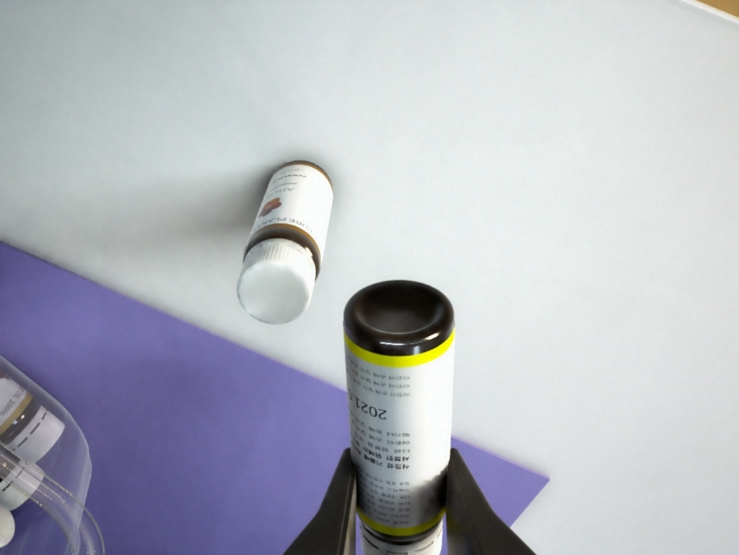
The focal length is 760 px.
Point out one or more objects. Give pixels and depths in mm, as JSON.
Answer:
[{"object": "bottle", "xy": [415, 415], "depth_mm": 162}]

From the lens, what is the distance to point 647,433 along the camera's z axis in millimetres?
336

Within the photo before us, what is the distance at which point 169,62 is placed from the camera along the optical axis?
0.864 feet

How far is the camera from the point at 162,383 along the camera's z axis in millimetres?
327

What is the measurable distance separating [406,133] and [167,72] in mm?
87

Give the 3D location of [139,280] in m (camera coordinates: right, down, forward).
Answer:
(-0.092, 0.001, 0.306)

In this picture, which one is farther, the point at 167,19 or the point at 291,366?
the point at 291,366

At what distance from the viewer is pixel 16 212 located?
292 millimetres

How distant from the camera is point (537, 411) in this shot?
0.332m

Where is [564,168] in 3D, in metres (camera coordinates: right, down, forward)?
(0.071, -0.040, 0.278)

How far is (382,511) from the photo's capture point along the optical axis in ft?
0.588

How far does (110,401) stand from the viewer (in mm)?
332

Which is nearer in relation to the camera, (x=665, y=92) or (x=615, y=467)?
(x=665, y=92)

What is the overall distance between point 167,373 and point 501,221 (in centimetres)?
15.4

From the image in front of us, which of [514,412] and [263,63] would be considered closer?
[263,63]

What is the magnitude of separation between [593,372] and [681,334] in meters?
0.038

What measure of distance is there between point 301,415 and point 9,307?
12.9 cm

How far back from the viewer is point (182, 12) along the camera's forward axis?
0.255m
